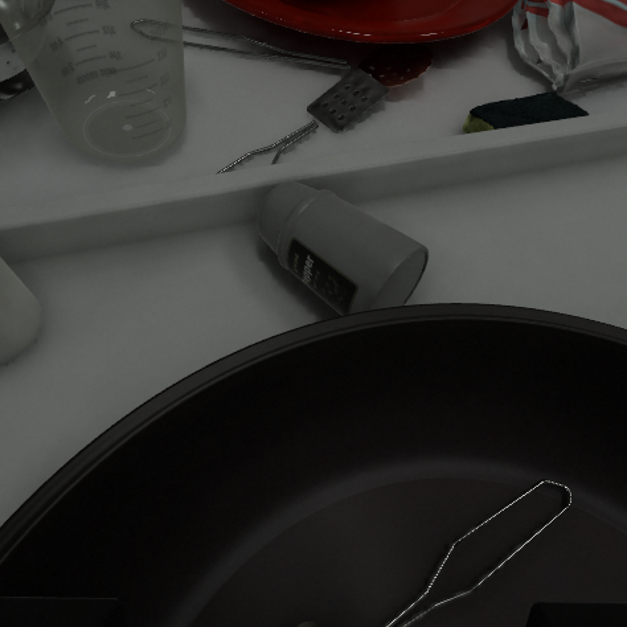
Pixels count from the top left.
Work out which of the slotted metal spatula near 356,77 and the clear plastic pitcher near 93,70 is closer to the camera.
clear plastic pitcher
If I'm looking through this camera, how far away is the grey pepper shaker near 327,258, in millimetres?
205
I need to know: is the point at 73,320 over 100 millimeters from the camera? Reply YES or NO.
YES
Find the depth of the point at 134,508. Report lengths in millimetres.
143
